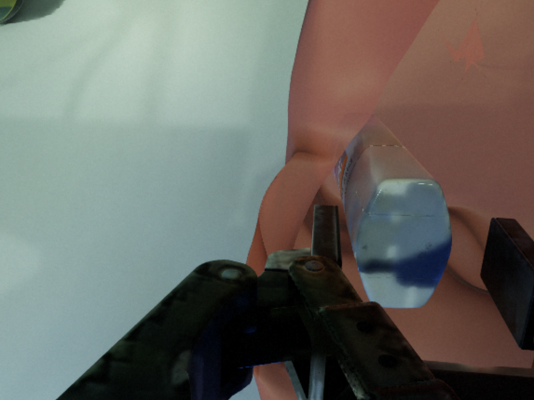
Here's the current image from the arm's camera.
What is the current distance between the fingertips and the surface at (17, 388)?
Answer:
30.0 centimetres
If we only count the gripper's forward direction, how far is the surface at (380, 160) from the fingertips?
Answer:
2.3 centimetres
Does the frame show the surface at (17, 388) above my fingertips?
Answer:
no
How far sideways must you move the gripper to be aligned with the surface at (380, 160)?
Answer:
left: 0.7 centimetres
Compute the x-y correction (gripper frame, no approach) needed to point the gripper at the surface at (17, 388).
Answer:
left: 21.9 centimetres; down: 16.8 centimetres
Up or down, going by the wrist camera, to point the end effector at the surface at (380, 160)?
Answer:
up
